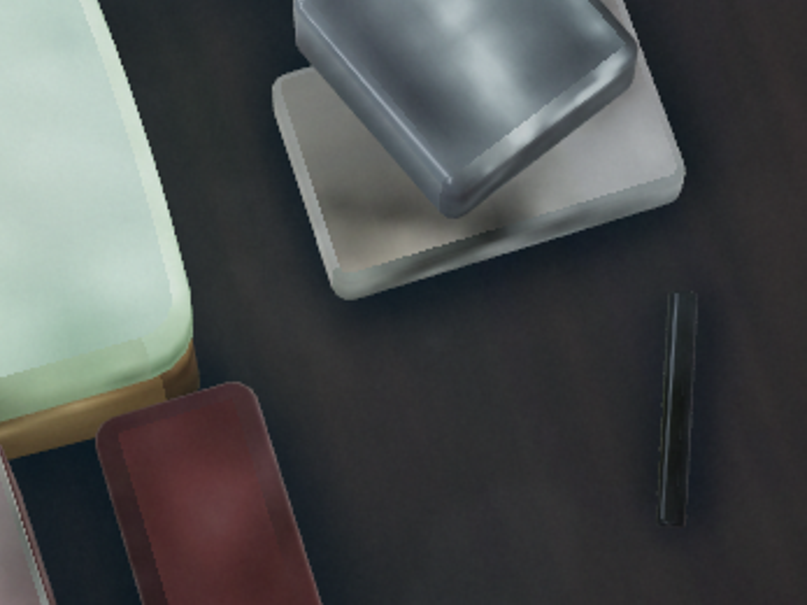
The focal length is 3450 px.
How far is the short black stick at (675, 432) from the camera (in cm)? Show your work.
Actual size ~ 4.2 cm
Edge pixels: (670, 528), (683, 291)
Size in the image = sqrt((683 - 670)**2 + (528 - 291)**2) = 237 px
Distance = focal length * actual size / size in the image = 3450 * 4.2 / 237 = 61.1 cm
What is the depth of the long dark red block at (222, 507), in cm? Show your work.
Actual size ~ 2.8 cm
Edge pixels: (123, 538), (285, 489)
Size in the image = sqrt((285 - 123)**2 + (538 - 489)**2) = 169 px
Distance = focal length * actual size / size in the image = 3450 * 2.8 / 169 = 57.2 cm
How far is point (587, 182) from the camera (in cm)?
59.8
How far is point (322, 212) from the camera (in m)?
0.599
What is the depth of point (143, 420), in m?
0.577
